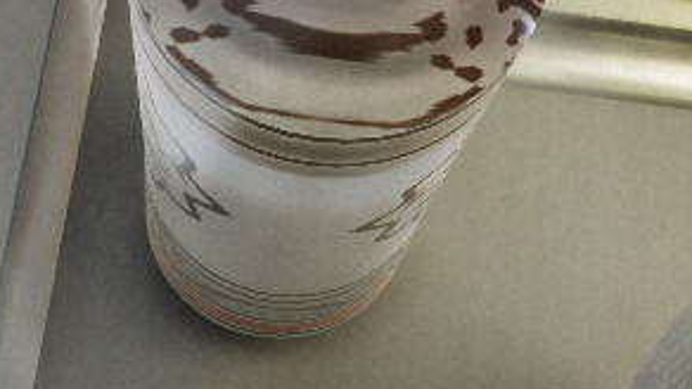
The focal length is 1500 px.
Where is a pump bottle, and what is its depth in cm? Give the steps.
Position in the image: (280, 190)
Opposite edges: (135, 60), (535, 25)
Apparent size = √((535 - 135)² + (60 - 25)²) = 402 px
Real size ≈ 7.8 cm
Depth = focal length × real size / apparent size = 1500 × 7.8 / 402 = 29.1 cm
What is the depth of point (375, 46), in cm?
26.6
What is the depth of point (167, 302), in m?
0.420
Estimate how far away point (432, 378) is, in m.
0.421
